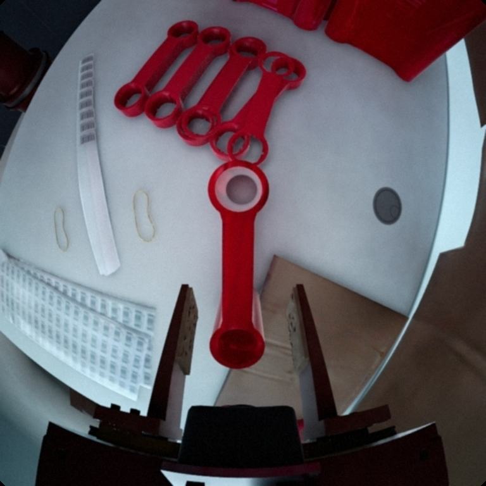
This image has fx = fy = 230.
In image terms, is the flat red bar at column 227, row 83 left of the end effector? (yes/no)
yes
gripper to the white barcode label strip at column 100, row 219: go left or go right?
left
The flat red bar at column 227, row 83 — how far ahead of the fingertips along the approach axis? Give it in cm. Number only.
18.8
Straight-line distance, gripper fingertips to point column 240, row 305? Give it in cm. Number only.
4.2
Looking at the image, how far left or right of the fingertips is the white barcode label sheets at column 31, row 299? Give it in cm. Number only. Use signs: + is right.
-30.7
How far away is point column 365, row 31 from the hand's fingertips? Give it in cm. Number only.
34.8
